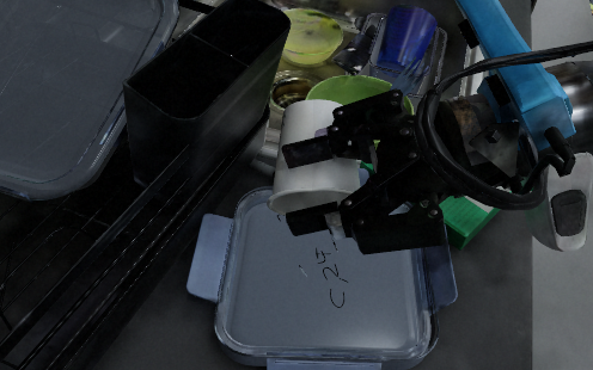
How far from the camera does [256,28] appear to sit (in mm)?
456

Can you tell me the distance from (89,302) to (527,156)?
33.1 centimetres

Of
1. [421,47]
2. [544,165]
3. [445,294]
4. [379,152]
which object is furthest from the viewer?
[421,47]

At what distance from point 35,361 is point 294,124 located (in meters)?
0.253

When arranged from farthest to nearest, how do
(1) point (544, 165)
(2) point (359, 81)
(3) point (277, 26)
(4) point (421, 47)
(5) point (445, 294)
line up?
(4) point (421, 47) → (2) point (359, 81) → (3) point (277, 26) → (5) point (445, 294) → (1) point (544, 165)

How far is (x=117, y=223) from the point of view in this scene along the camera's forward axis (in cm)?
32.2

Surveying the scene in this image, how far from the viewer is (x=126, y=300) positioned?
382mm

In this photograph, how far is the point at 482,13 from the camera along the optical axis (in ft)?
1.019

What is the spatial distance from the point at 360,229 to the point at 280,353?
115 millimetres

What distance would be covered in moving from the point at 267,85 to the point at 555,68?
23.5 centimetres

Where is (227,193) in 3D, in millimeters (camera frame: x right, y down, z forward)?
(-62, 8, 488)

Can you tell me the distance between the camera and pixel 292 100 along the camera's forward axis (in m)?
0.869

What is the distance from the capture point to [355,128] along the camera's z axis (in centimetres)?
39.8

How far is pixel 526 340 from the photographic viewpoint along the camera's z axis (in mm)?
408

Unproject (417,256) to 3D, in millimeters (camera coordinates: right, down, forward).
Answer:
(105, 61, 445)

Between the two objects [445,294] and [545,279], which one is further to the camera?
[545,279]

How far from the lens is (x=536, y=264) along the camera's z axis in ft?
4.907

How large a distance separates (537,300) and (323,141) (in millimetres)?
1259

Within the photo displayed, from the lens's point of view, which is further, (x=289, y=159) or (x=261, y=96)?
(x=261, y=96)

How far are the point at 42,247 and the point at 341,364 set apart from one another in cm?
25.6

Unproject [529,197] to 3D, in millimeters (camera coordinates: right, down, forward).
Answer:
(117, 6, 251)

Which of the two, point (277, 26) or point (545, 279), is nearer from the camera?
point (277, 26)

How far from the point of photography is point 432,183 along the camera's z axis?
0.347m
